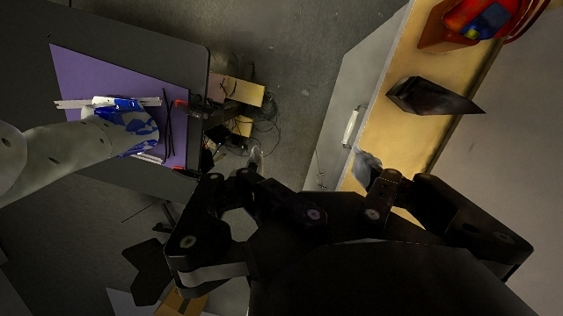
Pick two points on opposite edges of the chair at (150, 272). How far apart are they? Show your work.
Actual size ≈ 43.3 cm
Edges: (143, 241), (157, 300)
Size in pixels = √((157 - 143)² + (300 - 241)²) = 61 px
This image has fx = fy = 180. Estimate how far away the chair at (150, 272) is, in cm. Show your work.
Distance from the camera = focal length · actual size / size in pixels = 180 · 43.3 / 61 = 127.8 cm
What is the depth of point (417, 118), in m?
0.407
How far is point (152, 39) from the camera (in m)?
0.512
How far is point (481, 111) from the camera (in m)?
0.276
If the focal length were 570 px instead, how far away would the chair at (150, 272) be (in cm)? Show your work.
Distance from the camera = focal length · actual size / size in pixels = 570 · 43.3 / 61 = 404.6 cm
